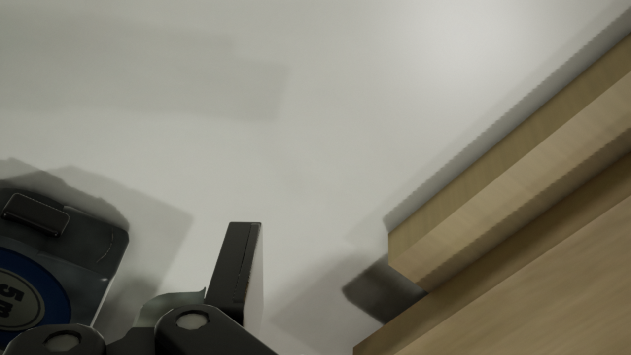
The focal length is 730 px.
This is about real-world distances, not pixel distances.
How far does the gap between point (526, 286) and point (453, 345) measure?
0.037m

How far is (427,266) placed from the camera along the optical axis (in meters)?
0.266

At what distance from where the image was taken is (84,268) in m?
0.264

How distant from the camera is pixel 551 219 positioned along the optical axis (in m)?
0.240

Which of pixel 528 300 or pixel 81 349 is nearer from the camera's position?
pixel 81 349

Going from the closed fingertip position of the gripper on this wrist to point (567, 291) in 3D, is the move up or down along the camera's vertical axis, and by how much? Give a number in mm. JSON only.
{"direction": "down", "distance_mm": 23}

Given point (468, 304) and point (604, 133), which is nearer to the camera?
point (604, 133)

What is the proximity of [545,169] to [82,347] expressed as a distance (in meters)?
0.173

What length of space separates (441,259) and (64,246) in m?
0.138

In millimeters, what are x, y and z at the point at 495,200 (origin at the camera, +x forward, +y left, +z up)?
(246, -61, -8)

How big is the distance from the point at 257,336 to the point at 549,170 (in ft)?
0.431

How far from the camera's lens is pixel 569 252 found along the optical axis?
0.763 ft

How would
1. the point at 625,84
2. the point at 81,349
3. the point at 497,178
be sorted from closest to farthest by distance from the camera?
the point at 81,349
the point at 625,84
the point at 497,178

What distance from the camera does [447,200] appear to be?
10.16 inches

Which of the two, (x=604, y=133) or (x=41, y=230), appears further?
(x=41, y=230)

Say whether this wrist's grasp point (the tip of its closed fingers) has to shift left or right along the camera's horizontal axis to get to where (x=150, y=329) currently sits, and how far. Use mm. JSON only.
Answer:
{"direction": "left", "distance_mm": 59}

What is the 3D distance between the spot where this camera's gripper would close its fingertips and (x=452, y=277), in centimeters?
10.1

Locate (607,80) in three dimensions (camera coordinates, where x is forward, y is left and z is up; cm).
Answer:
(22.1, -8.9, 3.0)

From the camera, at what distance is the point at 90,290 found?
268mm

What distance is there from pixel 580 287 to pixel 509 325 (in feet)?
0.093

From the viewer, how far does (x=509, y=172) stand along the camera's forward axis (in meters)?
0.239

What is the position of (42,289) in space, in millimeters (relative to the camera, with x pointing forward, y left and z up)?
(267, 100, -41)

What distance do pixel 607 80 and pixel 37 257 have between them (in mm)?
201

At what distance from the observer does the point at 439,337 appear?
26.0 centimetres

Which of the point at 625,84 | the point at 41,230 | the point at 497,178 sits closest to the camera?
the point at 625,84

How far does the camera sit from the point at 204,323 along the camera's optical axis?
4.37 inches

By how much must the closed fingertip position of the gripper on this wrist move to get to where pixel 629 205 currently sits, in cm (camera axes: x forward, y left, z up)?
(5.1, -6.4, 0.6)
